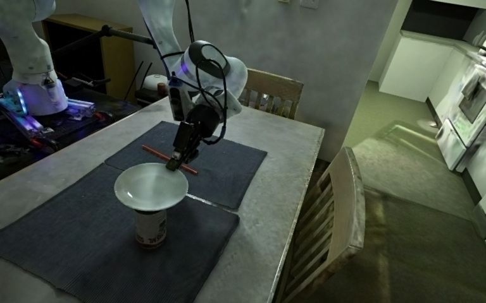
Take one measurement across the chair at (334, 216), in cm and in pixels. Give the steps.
True size ≈ 39.6 cm
Edge pixels: (311, 294), (354, 155)
Size in pixels = √((354 - 311)² + (294 - 155)²) = 145 px
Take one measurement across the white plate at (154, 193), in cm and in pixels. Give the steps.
True size ≈ 13.9 cm
Edge pixels: (113, 187), (188, 187)
Size in pixels = 188 - 113 = 75 px
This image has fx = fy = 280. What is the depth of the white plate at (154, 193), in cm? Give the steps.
Depth = focal length × true size / size in pixels = 280 × 13.9 / 75 = 51.9 cm
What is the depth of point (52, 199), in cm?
68.3
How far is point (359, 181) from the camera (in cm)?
71.5
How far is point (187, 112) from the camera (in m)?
0.708
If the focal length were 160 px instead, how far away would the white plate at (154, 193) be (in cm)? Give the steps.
Depth = focal length × true size / size in pixels = 160 × 13.9 / 75 = 29.7 cm
